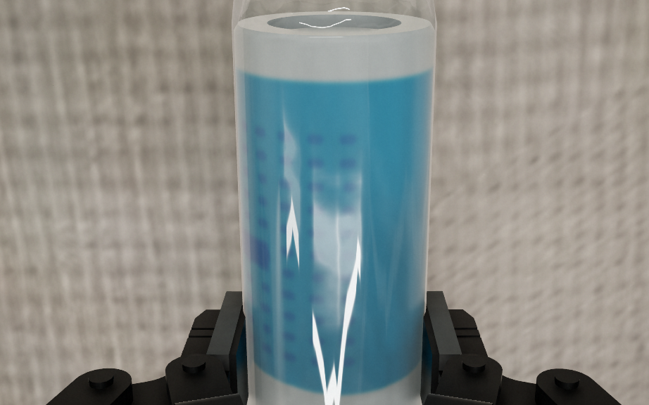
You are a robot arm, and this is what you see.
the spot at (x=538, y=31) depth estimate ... 271 millimeters.
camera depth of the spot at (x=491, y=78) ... 276 millimeters.
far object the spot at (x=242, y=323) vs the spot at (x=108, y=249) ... The spot at (x=108, y=249).
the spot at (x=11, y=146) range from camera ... 286 millimeters.
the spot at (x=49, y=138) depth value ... 285 millimeters.
